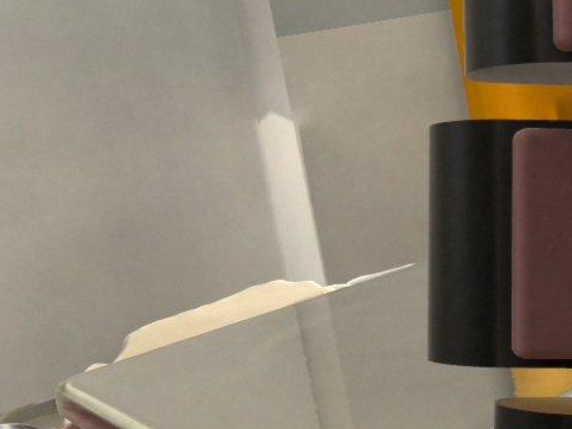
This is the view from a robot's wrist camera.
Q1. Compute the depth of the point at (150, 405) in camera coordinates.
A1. 39.4 cm

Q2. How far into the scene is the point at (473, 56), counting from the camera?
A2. 10.6 cm

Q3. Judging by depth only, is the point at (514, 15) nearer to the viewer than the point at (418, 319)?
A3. yes

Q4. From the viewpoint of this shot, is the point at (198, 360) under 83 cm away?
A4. yes

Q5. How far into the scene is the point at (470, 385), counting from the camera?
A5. 34.2 cm

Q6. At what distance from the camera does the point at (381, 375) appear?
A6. 37.3 cm

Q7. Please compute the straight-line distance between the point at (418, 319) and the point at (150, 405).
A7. 12.2 cm

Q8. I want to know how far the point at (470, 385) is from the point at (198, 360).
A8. 14.5 cm

